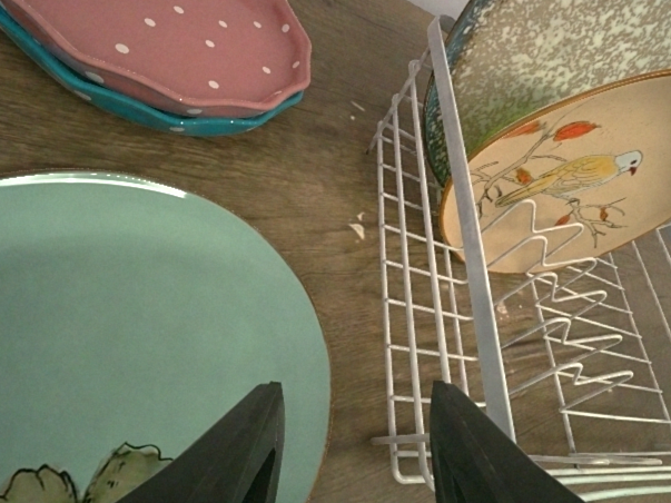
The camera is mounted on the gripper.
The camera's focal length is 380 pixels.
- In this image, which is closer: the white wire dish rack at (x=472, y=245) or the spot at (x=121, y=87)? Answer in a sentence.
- Between the white wire dish rack at (x=472, y=245) and the spot at (x=121, y=87), the one that comes first in depth is the white wire dish rack at (x=472, y=245).
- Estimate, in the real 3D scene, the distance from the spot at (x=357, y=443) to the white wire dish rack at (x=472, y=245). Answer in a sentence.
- The distance separating the spot at (x=357, y=443) and the white wire dish rack at (x=472, y=245) is roughly 138 mm.
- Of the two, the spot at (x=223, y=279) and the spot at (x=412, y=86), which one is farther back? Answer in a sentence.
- Comparing the spot at (x=223, y=279) with the spot at (x=412, y=86), the object at greater depth is the spot at (x=412, y=86).
